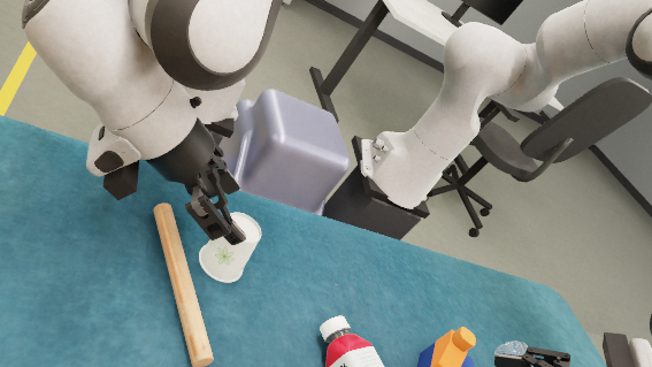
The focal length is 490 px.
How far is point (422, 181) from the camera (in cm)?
106.9
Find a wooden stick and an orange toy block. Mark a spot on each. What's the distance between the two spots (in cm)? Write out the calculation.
Wooden stick: pixel (184, 304), depth: about 61.4 cm
Orange toy block: pixel (446, 348), depth: about 74.0 cm
Gap in the image plane: about 38.1 cm
Depth gap = 74.0 - 61.4 = 12.6 cm
Straight-line distance = sqrt(gap in the image plane^2 + depth gap^2) = sqrt(38.1^2 + 12.6^2) = 40.1 cm
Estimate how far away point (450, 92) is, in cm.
96.0
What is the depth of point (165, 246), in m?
0.669
